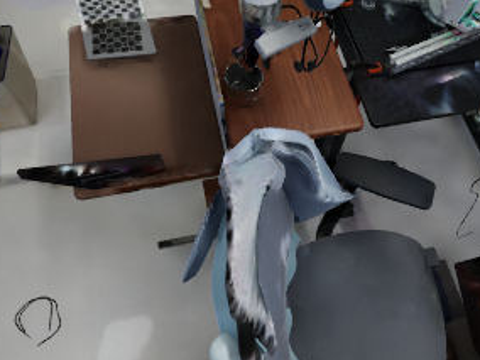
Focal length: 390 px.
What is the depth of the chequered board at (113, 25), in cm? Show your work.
Real size ≈ 19.4 cm
Opposite edges: (81, 30), (146, 20)
Size in the image = √((146 - 81)² + (30 - 20)²) = 66 px
Depth = focal length × real size / size in the image = 390 × 19.4 / 66 = 114.6 cm
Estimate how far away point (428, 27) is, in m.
1.187
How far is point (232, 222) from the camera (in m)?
0.596
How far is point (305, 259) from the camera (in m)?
1.147
